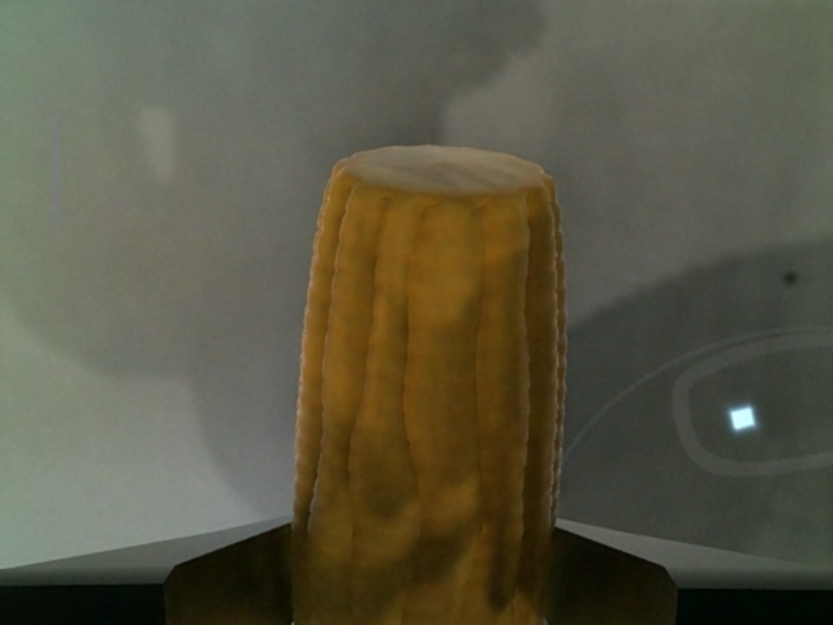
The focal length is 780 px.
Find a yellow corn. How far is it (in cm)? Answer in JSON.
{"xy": [417, 259], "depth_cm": 11.6}
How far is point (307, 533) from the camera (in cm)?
14.7
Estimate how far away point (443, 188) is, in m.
0.118
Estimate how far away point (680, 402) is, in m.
0.213
